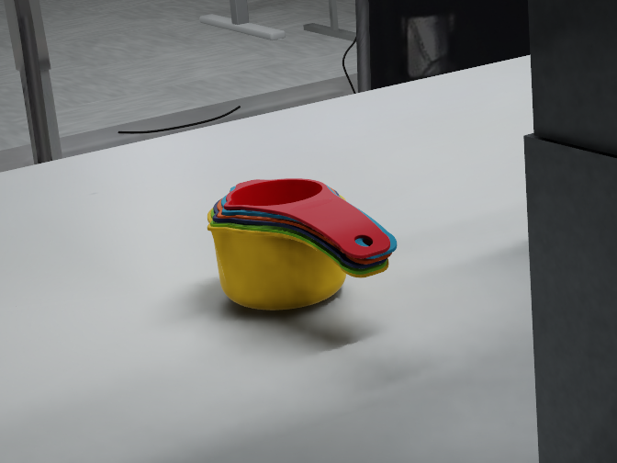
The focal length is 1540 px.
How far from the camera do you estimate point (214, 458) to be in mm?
735

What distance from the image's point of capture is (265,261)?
0.894 m

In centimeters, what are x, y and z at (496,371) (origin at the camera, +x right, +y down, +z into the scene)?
(9.8, 7.3, 80.2)

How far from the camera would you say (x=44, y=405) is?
0.813 metres

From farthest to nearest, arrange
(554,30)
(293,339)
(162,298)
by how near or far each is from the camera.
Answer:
(162,298)
(293,339)
(554,30)

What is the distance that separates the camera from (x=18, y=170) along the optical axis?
1.276 meters

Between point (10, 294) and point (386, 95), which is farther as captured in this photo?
point (386, 95)

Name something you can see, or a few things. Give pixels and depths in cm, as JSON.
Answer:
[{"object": "dark blue measuring cup", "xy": [233, 220], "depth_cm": 89.7}, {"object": "red measuring cup", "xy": [352, 224], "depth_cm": 86.0}, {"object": "yellow measuring cup", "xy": [273, 285], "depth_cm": 89.9}]

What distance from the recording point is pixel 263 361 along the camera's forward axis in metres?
0.843

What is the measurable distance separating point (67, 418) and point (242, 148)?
1.696ft

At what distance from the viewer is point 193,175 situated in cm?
121.2

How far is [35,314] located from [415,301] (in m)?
0.233

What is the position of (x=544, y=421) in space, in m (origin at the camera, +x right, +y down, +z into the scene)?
(0.087, 0.070, 0.567)

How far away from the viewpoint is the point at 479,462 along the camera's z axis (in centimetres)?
70.6

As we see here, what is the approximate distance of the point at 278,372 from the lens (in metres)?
0.826

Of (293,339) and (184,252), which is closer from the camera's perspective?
(293,339)

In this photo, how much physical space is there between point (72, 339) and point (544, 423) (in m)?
0.402

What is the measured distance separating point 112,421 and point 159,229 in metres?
0.318
